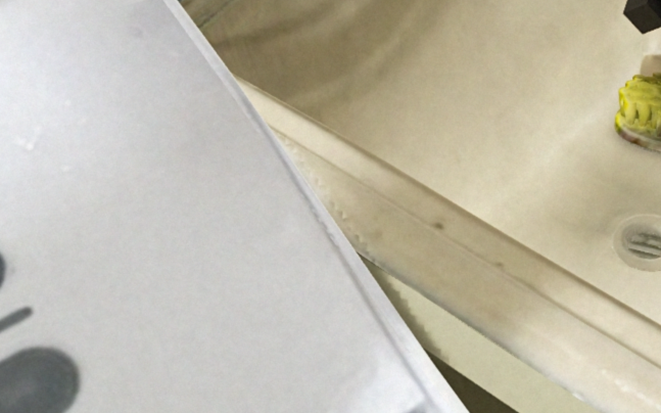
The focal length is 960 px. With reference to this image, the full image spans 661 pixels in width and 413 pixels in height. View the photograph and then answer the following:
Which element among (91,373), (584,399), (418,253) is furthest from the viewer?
(418,253)

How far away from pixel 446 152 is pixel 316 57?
16.4 cm

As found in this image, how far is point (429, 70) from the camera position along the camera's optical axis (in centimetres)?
65.2

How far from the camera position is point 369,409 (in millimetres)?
228

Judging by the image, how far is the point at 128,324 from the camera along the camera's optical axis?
0.233 meters

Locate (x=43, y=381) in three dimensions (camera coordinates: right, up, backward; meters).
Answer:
(-0.064, -0.039, -0.226)

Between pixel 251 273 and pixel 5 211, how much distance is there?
2.40 inches

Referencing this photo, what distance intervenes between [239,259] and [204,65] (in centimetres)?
5.9

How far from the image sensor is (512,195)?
29.31 inches

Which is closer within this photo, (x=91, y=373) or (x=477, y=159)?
(x=91, y=373)

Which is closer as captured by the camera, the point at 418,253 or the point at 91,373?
the point at 91,373

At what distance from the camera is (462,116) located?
69.6 centimetres

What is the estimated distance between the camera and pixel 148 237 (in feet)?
0.801

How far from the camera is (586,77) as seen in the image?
795 millimetres

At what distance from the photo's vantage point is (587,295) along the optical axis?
354 millimetres

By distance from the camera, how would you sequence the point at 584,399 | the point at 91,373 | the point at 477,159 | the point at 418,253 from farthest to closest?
the point at 477,159, the point at 418,253, the point at 584,399, the point at 91,373

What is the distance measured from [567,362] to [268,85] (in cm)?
28.0

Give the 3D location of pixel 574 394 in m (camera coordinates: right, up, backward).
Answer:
(0.083, -0.064, -0.321)

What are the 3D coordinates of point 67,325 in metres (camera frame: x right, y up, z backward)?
(-0.060, -0.028, -0.232)

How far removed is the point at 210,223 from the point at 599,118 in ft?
2.004

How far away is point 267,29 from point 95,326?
326 mm

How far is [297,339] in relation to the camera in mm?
235
